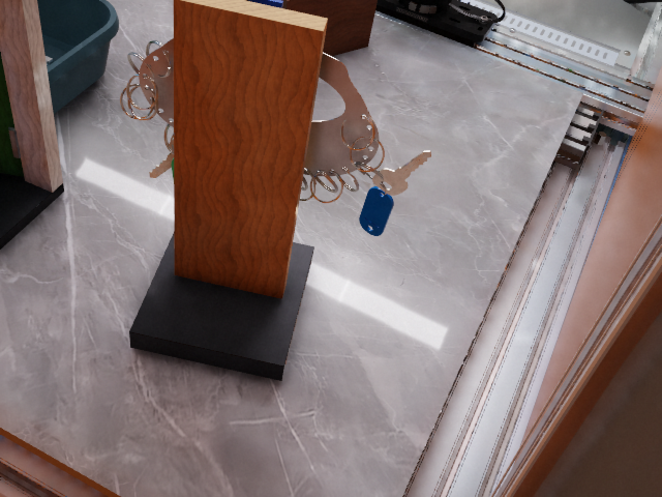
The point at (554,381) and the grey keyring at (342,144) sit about 25 cm from each other.
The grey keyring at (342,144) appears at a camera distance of 53 cm.
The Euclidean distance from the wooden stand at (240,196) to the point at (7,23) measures 22 cm.
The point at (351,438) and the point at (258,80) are 27 cm apart.
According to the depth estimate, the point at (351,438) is 56 cm from the camera.
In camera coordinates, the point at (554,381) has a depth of 59 cm.
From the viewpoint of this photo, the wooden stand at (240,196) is 55 cm away.
